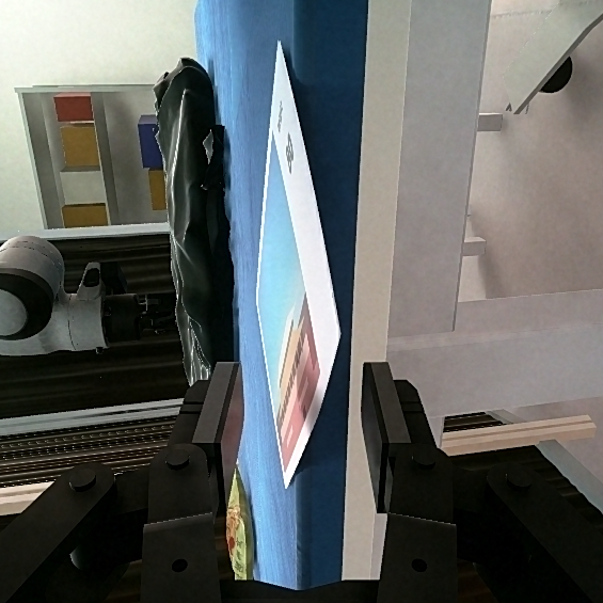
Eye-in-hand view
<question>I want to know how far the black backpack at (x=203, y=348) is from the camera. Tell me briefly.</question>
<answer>Estimated at 50.3 centimeters.</answer>
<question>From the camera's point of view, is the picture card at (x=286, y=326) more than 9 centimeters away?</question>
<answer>yes</answer>
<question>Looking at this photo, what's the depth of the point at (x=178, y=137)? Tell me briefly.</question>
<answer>Somewhere near 51.2 centimeters.</answer>
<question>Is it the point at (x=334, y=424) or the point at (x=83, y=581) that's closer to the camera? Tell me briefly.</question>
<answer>The point at (x=83, y=581), I think.</answer>
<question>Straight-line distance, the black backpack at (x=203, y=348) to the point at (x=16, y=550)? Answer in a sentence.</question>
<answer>I'd say 40.7 centimeters.</answer>
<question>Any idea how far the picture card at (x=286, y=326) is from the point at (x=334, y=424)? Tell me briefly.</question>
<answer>Approximately 3.9 centimeters.</answer>
